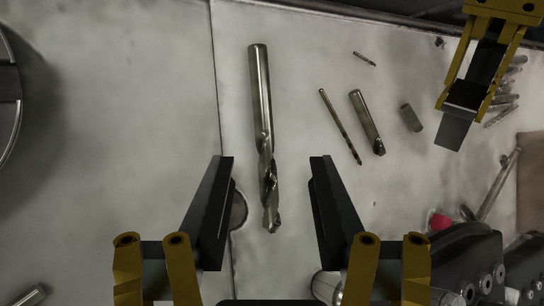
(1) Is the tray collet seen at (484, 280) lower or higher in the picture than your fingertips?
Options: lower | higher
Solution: lower
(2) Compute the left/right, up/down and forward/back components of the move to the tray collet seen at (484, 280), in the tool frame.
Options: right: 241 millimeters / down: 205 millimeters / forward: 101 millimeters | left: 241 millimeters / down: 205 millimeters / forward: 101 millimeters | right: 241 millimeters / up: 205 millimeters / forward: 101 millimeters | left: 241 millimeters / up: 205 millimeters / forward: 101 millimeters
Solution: right: 241 millimeters / down: 205 millimeters / forward: 101 millimeters
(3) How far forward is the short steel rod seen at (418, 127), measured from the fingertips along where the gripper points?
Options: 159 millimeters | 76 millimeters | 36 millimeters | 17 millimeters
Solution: 159 millimeters
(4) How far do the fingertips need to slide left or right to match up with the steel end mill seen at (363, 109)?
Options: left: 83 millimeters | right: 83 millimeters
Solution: right: 83 millimeters
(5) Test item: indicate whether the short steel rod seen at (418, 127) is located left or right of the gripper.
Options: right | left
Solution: right
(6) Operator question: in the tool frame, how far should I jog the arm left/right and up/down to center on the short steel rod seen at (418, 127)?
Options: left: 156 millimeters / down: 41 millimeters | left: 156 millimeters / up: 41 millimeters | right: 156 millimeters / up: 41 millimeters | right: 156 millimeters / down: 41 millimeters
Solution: right: 156 millimeters / down: 41 millimeters
